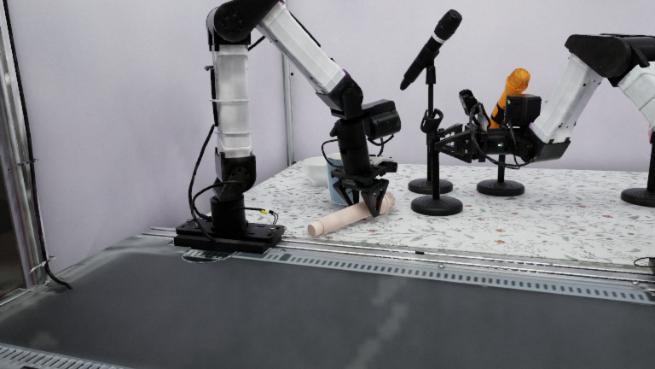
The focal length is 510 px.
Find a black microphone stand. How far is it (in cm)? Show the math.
Location: (424, 207)
Endpoints: (436, 108), (436, 216)
Span in the image = 216 - 108 = 108 px
Real span ~ 23.0 cm
Depth = focal length * real span / span in the image = 510 * 23.0 / 108 = 108.6 cm
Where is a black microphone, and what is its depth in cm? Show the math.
Location: (447, 22)
Endpoints: (429, 49), (458, 12)
Span in the image = sqrt((458 - 429)**2 + (49 - 12)**2) = 47 px
Real span ~ 10.2 cm
Depth = focal length * real span / span in the image = 510 * 10.2 / 47 = 110.7 cm
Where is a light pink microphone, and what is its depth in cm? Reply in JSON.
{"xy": [337, 218], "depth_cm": 99.9}
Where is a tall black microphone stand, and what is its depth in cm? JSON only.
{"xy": [431, 77], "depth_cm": 121.8}
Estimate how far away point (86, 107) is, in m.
0.89
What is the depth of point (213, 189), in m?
0.96
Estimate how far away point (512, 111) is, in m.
1.05
